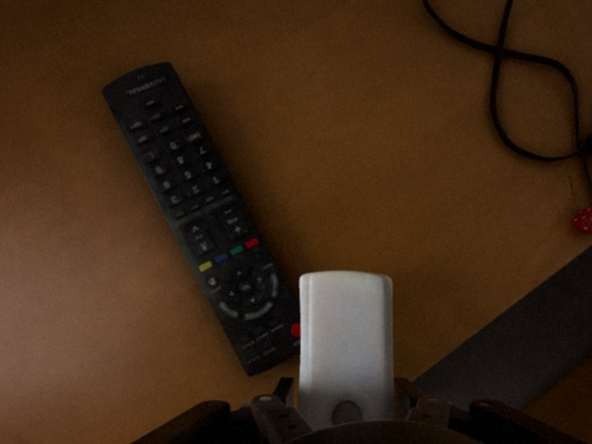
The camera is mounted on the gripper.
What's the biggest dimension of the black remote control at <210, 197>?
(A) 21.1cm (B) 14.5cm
A
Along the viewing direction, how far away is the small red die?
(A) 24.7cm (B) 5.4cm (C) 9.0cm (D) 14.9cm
A
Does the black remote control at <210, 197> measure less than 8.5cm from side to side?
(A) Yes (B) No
A
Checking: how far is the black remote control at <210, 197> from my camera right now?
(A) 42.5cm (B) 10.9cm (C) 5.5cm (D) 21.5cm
D
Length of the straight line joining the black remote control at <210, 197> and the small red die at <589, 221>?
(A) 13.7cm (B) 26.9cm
B
